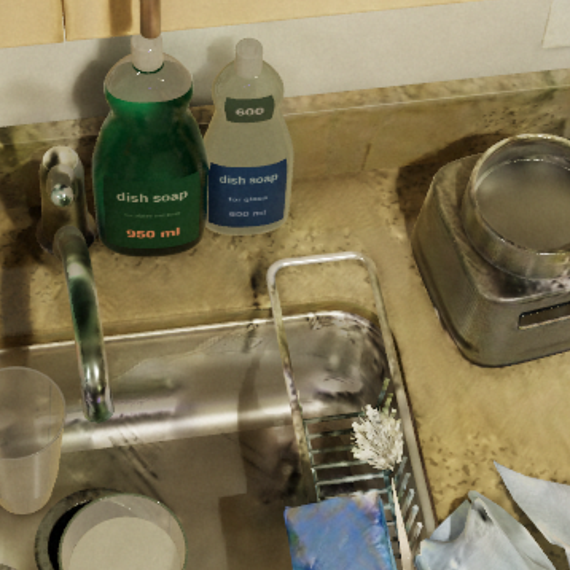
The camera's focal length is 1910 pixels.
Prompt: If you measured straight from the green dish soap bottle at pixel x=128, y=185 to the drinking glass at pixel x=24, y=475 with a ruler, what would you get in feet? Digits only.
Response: 0.9

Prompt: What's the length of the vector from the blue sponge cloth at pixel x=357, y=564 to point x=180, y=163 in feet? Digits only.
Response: 1.2

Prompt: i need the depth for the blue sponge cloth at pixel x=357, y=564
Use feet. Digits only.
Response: 5.0

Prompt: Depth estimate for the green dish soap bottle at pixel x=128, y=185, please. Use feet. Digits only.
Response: 5.2

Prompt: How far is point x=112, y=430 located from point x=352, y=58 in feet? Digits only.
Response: 1.4

